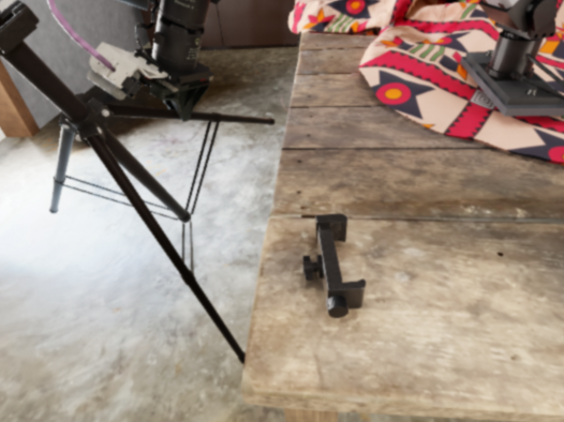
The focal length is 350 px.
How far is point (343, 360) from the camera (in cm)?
27.7
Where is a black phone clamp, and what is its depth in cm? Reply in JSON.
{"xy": [329, 275], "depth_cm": 30.5}
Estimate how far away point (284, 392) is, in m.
0.260
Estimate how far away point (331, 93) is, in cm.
67.1
